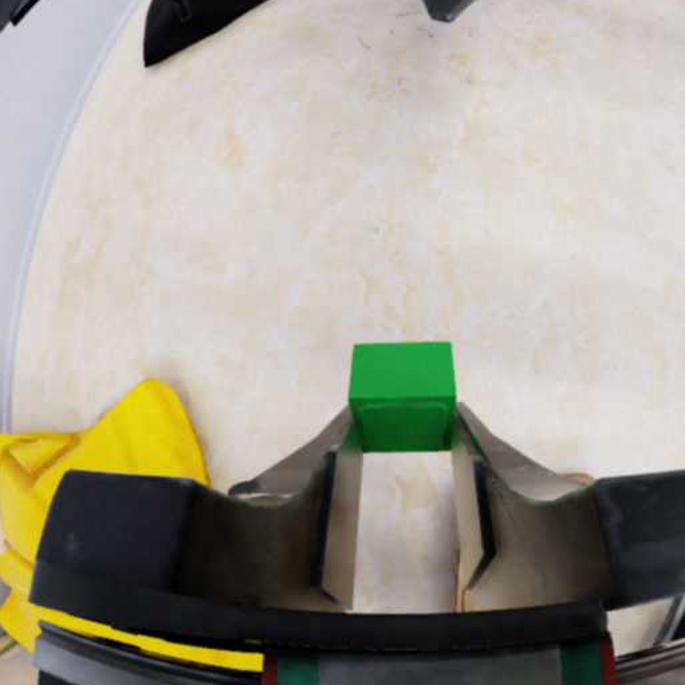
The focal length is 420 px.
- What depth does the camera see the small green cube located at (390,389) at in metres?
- approx. 0.121 m
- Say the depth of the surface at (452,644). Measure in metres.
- approx. 0.024 m
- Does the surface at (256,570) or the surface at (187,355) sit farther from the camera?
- the surface at (187,355)
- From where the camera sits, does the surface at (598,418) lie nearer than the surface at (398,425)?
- no
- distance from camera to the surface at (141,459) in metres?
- approx. 0.288 m
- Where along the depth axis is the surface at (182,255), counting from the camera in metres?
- approx. 0.336 m
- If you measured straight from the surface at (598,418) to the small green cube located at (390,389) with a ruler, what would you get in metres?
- approx. 0.214 m
